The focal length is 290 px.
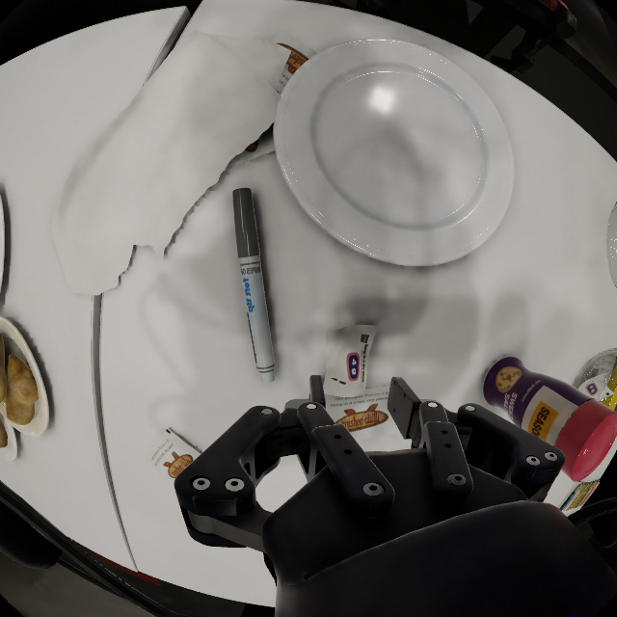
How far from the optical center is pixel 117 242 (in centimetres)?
18.6

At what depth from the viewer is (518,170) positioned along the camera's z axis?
0.600 feet

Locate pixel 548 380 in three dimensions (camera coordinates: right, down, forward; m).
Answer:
(0.169, 0.051, 0.150)

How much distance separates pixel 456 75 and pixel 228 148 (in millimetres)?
193

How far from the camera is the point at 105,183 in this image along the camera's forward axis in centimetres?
17.6

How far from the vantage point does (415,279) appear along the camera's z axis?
0.20m

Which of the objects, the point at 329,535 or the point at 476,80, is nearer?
the point at 329,535

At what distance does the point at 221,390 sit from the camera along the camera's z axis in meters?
0.21

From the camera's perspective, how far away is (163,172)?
178mm

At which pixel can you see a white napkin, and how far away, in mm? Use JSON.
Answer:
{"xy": [194, 140], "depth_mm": 174}

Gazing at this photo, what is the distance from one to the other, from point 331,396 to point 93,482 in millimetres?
307

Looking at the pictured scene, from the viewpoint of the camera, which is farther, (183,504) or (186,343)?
(186,343)

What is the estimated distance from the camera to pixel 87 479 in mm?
233

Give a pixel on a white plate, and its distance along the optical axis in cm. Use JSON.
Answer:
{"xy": [374, 136], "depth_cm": 17.8}

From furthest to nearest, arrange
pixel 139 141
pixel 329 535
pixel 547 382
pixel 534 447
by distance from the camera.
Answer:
pixel 139 141
pixel 547 382
pixel 534 447
pixel 329 535

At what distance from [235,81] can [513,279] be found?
27.1 centimetres

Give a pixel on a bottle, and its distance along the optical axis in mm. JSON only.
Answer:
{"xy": [520, 393], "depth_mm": 164}

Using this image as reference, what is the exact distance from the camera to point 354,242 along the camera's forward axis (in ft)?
0.60

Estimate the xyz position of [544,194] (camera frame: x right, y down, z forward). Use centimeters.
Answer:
(21.3, -10.3, 18.6)

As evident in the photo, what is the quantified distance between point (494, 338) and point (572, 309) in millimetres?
111

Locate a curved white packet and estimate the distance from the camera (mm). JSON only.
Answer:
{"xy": [342, 382], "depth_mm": 198}
